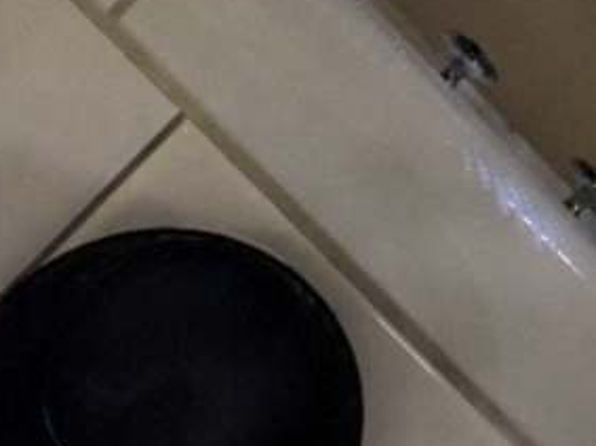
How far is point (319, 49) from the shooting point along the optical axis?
0.849ft

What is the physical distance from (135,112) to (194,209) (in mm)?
25

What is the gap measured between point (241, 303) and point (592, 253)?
3.04 inches

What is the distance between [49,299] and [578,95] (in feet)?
3.186

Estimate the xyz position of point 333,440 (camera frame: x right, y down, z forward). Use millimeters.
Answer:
(7, 45, 250)

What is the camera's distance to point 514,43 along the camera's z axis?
115.9cm

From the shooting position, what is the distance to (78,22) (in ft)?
0.857

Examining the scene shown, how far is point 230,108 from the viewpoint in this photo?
0.264 metres

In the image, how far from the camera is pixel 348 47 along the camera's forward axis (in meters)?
0.258

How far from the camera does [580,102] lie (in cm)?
116.9

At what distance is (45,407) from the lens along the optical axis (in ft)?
0.916

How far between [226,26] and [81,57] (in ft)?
0.108

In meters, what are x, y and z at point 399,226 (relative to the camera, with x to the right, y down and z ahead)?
(0.022, 0.001, 0.268)

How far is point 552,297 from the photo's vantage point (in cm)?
26.8

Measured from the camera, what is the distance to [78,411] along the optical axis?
27.9cm

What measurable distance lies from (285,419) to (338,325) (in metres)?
0.053

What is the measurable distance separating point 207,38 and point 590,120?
959mm

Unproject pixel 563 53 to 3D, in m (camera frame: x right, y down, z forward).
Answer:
(0.245, -0.157, 1.159)
